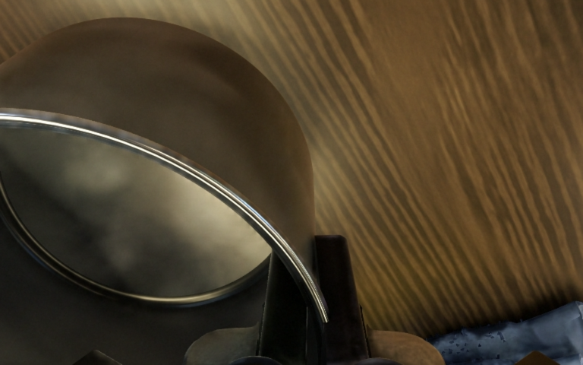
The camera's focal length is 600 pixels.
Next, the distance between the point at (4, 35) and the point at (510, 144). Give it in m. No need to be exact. About 0.14 m.
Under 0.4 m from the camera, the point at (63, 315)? yes
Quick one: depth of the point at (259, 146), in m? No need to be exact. It's 0.11 m away.
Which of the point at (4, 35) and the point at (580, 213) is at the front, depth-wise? The point at (4, 35) is closer.
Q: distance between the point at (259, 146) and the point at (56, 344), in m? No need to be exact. I get 0.09 m.
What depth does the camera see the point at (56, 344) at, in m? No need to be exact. The point at (56, 344) sits about 0.16 m away.
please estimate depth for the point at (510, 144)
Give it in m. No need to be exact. I'd say 0.18 m.
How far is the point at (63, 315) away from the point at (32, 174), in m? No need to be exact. They're about 0.04 m apart.
